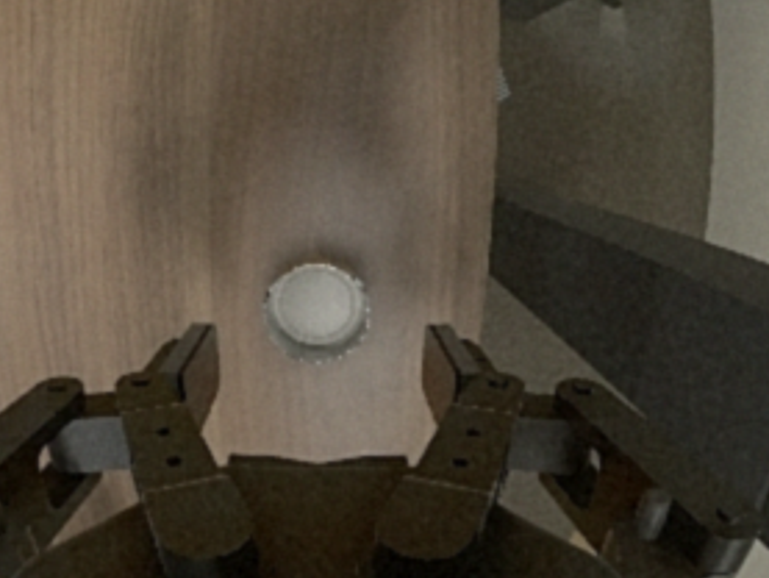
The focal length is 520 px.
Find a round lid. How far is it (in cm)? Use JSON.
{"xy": [320, 309], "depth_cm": 19.9}
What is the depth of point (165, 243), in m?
0.194
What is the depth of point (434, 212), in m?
0.194
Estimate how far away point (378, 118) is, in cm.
18.8
